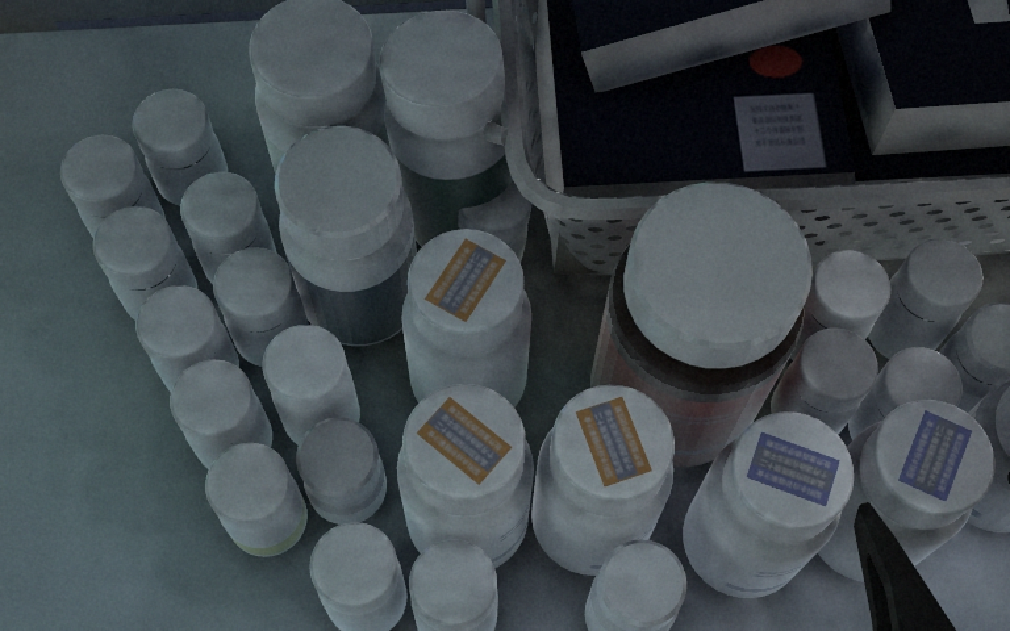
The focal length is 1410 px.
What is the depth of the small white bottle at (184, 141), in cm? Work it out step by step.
Actual size ≈ 2.9 cm
Endpoints: (144, 158), (212, 130)
Size in the image = √((212 - 144)² + (158 - 130)²) = 74 px
Distance from the camera = focal length × actual size / size in the image = 1410 × 2.9 / 74 = 55.3 cm
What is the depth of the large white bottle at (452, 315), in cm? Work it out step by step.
Actual size ≈ 4.5 cm
Endpoints: (402, 314), (530, 319)
Size in the image = √((530 - 402)² + (319 - 314)²) = 128 px
Distance from the camera = focal length × actual size / size in the image = 1410 × 4.5 / 128 = 49.6 cm
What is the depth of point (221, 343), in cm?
52.1
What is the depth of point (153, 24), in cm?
61.3
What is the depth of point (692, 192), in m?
0.450
